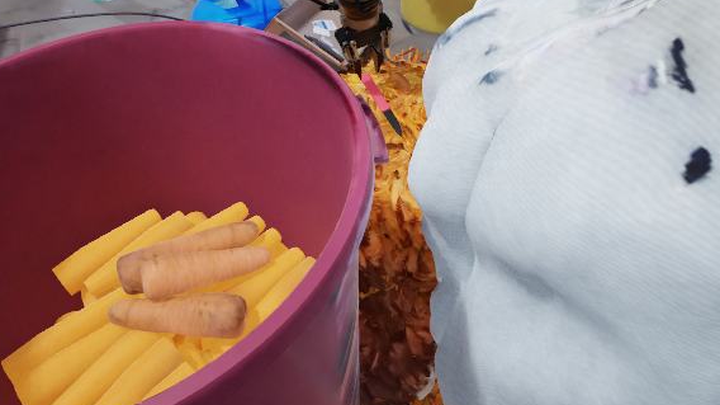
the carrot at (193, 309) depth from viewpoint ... 0.53 meters
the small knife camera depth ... 0.91 meters
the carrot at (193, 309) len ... 0.15 meters
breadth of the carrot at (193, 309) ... 0.04 meters
